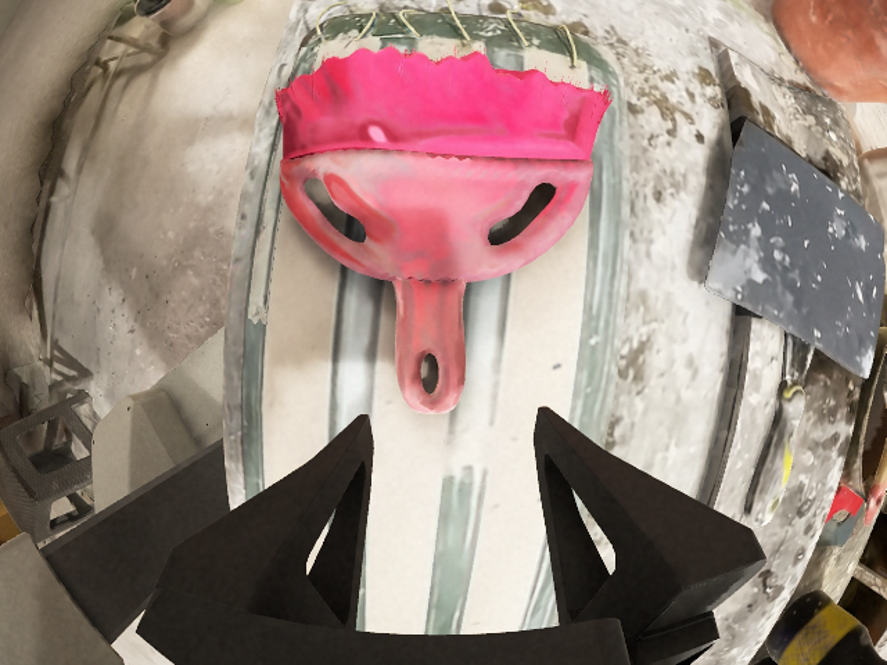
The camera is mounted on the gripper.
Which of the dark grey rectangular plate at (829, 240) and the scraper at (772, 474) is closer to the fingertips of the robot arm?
the scraper
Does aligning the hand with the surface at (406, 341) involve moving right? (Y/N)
N
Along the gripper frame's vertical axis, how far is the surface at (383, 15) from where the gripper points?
17 centimetres up
